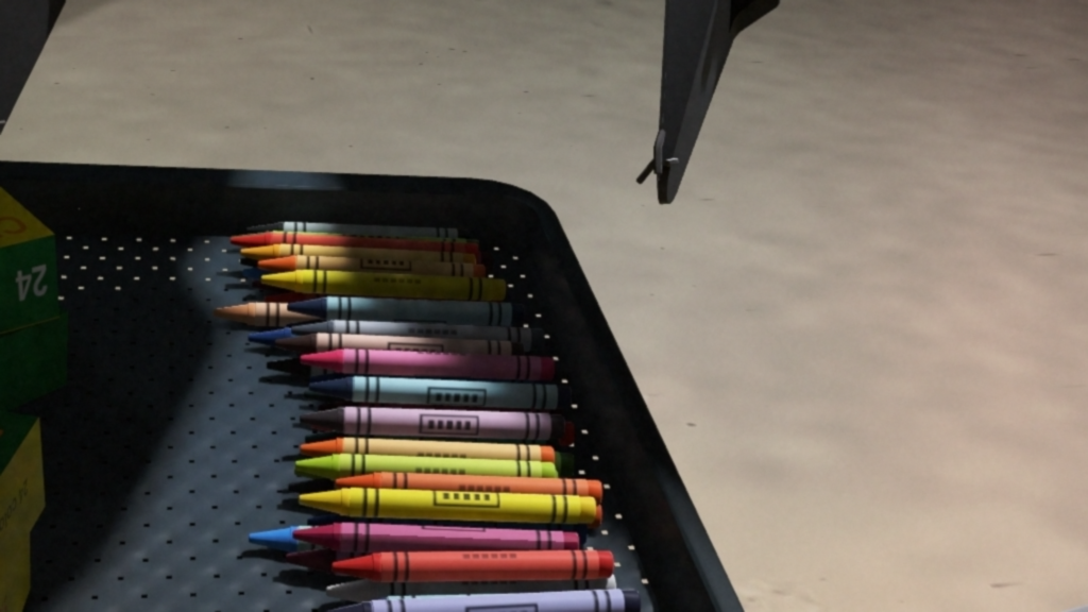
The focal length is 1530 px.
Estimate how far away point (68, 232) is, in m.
0.590
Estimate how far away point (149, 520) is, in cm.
44.3
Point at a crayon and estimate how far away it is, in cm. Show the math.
Location: (474, 566)
Opposite edges: (331, 568), (614, 564)
Size in the image = √((614 - 331)² + (568 - 564)²) = 283 px
Real size ≈ 7.8 cm
Distance = focal length × real size / size in the image = 1530 × 7.8 / 283 = 42.2 cm
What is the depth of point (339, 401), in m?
0.503
